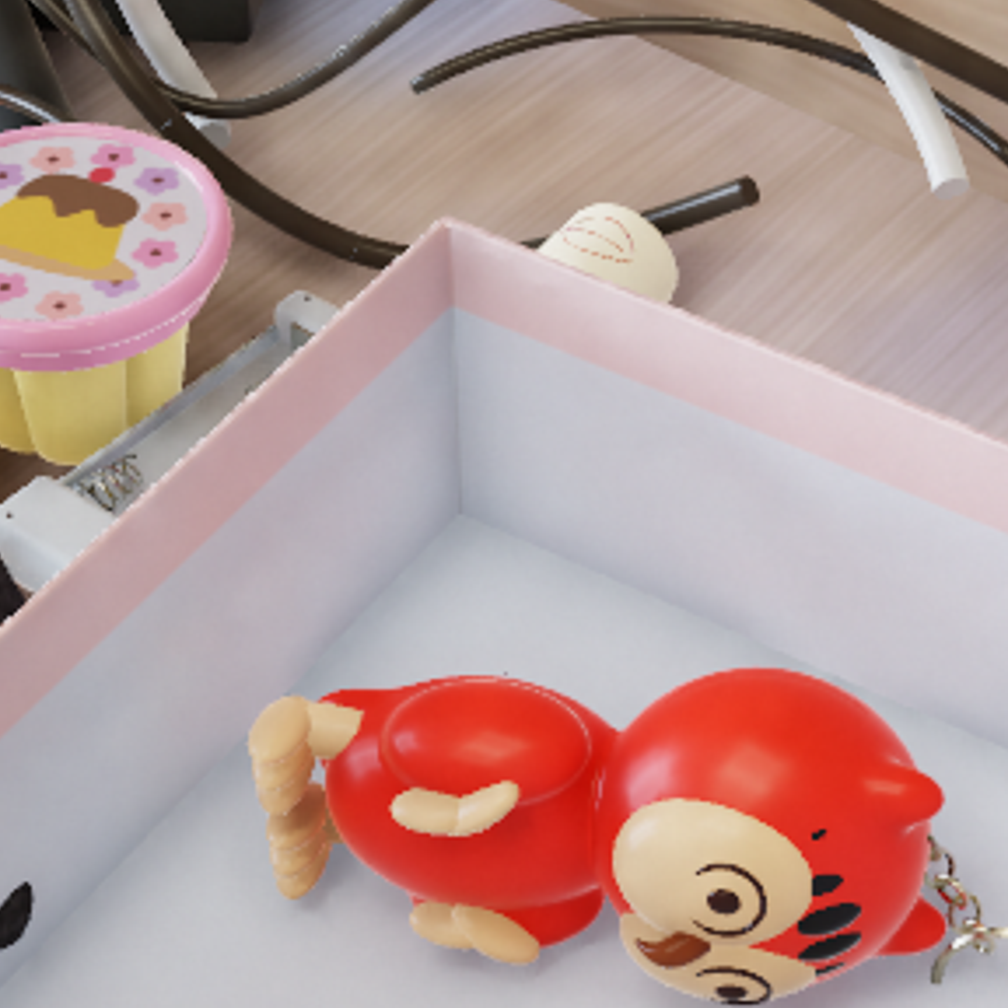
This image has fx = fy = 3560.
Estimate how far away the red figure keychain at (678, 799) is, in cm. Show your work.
True span ~ 4.4 cm
Edge pixels: (677, 990), (680, 686)
Apparent span = sqrt((680 - 677)**2 + (990 - 686)**2) = 304 px
Depth = focal length * true span / apparent span = 3560 * 4.4 / 304 = 51.5 cm
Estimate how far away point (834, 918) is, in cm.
50.6
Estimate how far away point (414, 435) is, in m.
0.579
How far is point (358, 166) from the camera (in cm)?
68.1
